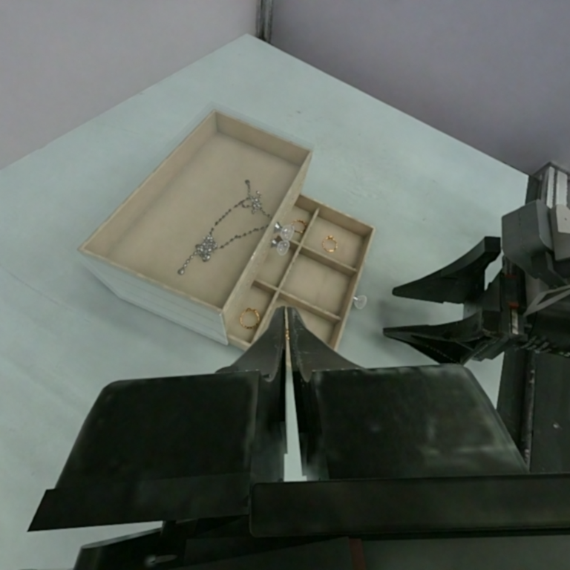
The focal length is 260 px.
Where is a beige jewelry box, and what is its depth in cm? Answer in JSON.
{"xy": [217, 211], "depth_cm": 24.1}
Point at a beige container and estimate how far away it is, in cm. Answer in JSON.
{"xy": [286, 231], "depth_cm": 26.1}
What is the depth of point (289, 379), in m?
0.288
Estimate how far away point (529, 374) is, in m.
0.348
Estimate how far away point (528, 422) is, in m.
0.314
